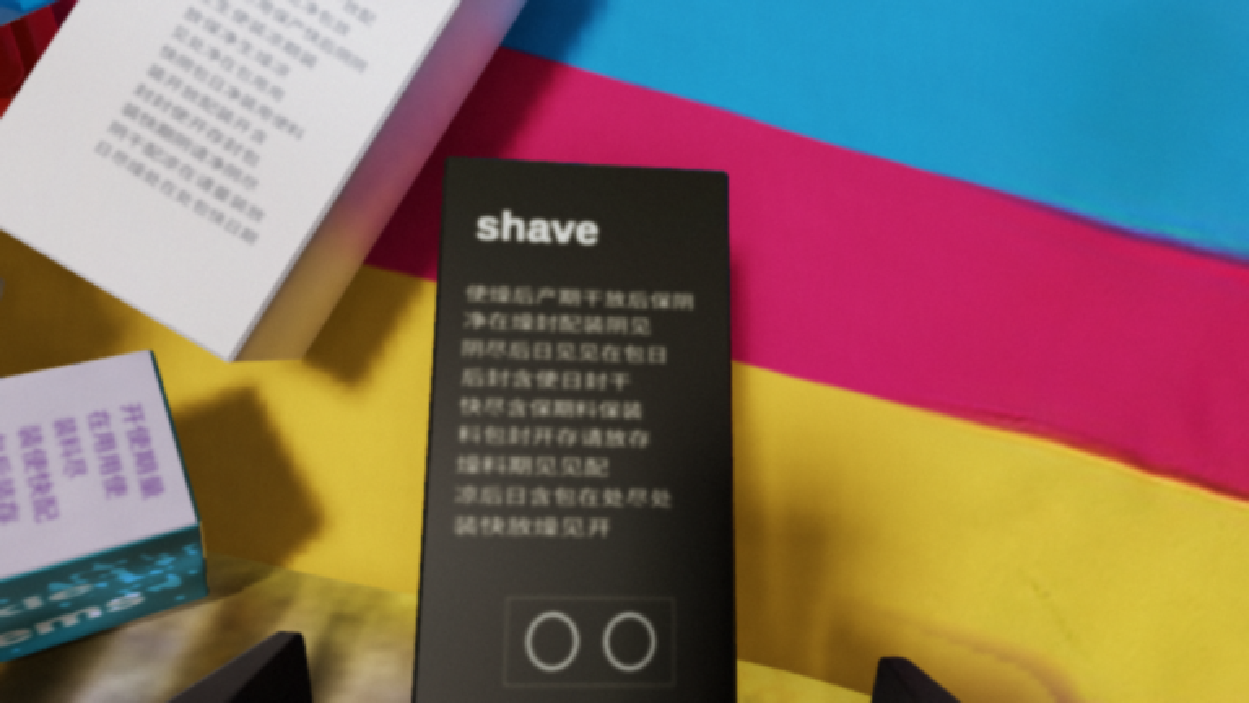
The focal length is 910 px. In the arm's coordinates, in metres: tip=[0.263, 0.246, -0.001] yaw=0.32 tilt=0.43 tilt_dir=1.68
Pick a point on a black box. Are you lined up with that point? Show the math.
Black box: at (514, 604)
Spot straight below the gripper: (588, 675)
Gap right in the picture ≈ -0.009 m
Gap up in the picture ≈ 0.007 m
Picture right, in the arm's axes = (cos(yaw), sin(yaw)) = (cos(0.32), sin(0.32)) = (0.949, 0.315)
Picture up, in the arm's axes = (-sin(yaw), cos(yaw)) = (-0.315, 0.949)
Move = gap right × picture right + gap up × picture up = -0.009 × (0.949, 0.315) + 0.007 × (-0.315, 0.949) = (-0.011, 0.004) m
Target = tip + move = (0.263, 0.246) + (-0.011, 0.004) = (0.252, 0.250) m
Distance to move = √((-0.011)² + 0.004²) = 0.012 m
Lined up (within 0.02 m)? 0.012 < 0.02, so yes
